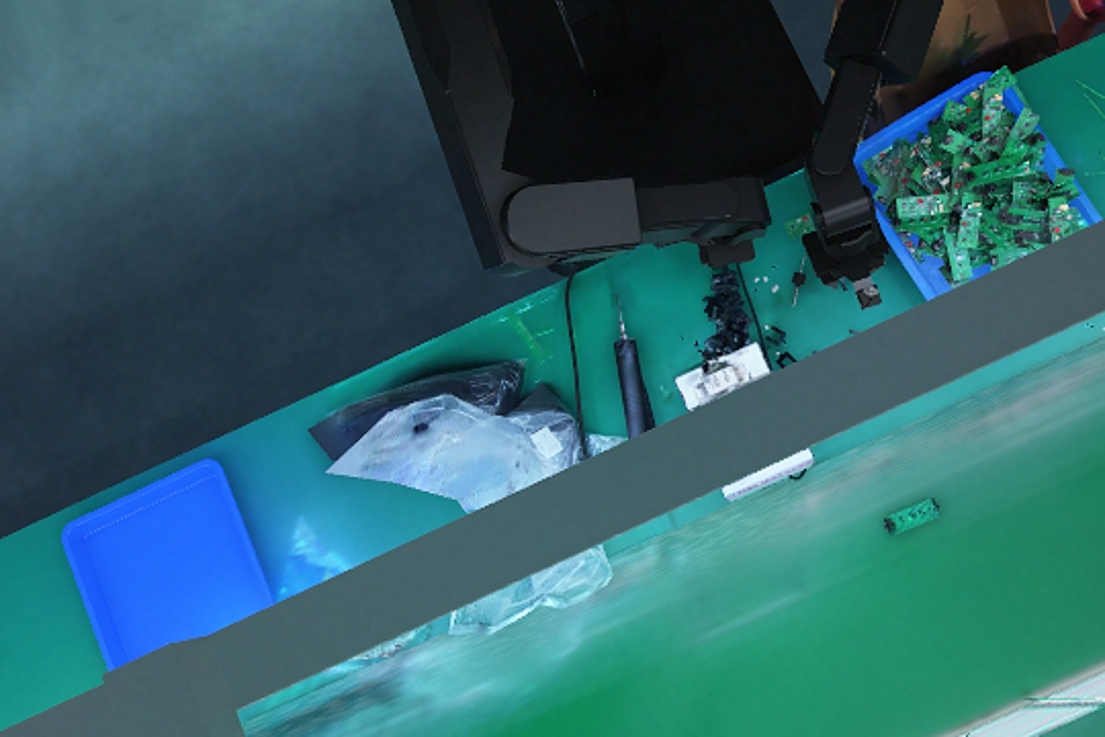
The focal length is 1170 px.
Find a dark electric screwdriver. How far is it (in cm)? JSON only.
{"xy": [635, 394], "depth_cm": 164.3}
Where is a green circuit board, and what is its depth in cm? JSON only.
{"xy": [995, 170], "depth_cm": 159.6}
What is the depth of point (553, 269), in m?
2.36
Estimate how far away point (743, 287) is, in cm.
167.5
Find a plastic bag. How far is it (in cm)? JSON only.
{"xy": [432, 430], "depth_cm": 160.1}
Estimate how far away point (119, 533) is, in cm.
172.9
